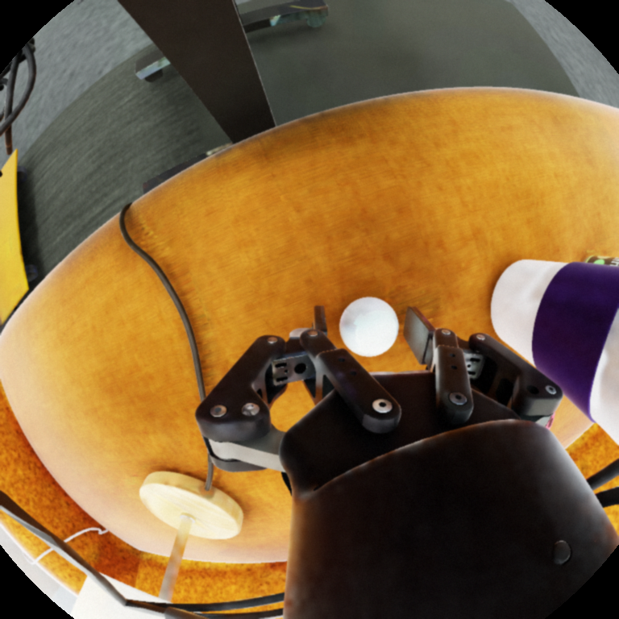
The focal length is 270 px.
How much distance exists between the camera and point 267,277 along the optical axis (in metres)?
0.18

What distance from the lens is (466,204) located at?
16.6cm

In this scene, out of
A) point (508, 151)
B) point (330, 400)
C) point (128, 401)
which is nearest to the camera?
point (330, 400)

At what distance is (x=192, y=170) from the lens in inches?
8.04

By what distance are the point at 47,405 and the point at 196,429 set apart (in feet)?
0.87

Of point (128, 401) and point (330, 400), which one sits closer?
point (330, 400)

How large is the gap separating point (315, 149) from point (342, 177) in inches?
1.39

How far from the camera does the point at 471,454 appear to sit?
0.03 m

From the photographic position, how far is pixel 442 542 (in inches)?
0.87

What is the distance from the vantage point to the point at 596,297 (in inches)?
2.92

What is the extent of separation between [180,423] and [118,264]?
6.01 inches

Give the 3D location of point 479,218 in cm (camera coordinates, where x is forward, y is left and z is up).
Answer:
(16.6, -12.9, 6.9)

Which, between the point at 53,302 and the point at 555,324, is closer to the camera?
the point at 555,324

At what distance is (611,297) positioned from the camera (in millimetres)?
65

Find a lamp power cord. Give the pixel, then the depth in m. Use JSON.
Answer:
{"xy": [183, 315], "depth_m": 0.179}

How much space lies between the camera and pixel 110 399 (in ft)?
0.68

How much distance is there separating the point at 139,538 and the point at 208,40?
29.13 inches

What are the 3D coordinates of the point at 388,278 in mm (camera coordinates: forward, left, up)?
(180, -54, 22)
